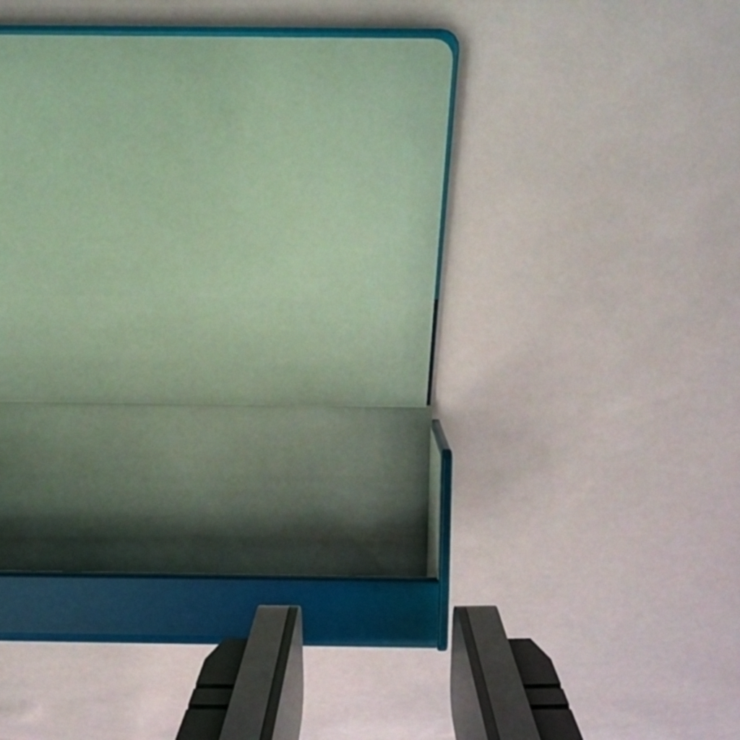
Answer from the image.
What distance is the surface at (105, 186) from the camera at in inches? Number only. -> 5.6
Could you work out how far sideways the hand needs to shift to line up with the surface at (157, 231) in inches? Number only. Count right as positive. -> -1.8
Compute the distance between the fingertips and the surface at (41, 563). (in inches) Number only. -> 4.5
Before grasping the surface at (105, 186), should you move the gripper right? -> no
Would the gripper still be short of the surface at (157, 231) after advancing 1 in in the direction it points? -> yes
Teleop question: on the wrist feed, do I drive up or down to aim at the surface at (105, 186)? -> up
